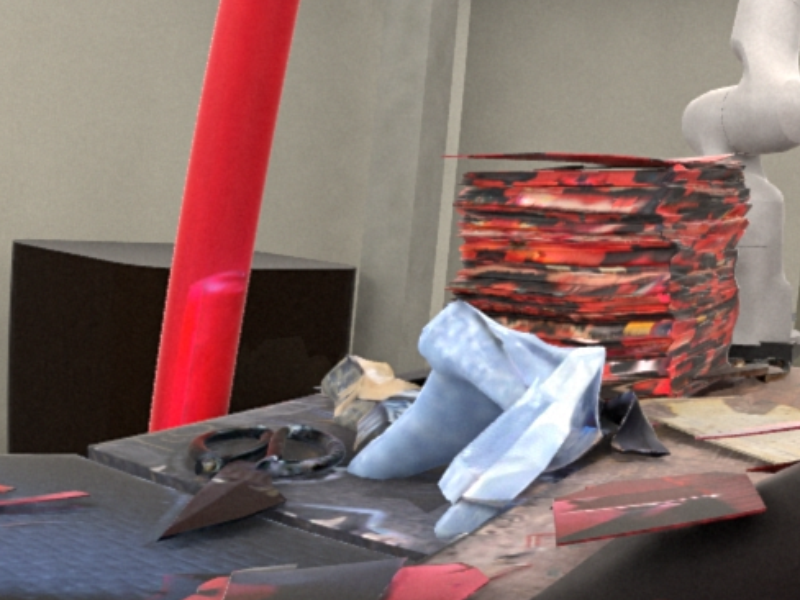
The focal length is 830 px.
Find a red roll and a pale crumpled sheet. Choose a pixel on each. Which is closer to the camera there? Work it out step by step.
Red roll: pixel (205, 328), depth: about 79.6 cm
Pale crumpled sheet: pixel (499, 423), depth: about 49.0 cm
Compare the depths: 49.0 < 79.6
Closer to the camera: pale crumpled sheet
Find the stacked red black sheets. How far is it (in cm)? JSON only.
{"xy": [628, 225], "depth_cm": 76.5}
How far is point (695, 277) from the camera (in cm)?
79.7
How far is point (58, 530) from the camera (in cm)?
41.3
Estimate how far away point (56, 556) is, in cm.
36.9
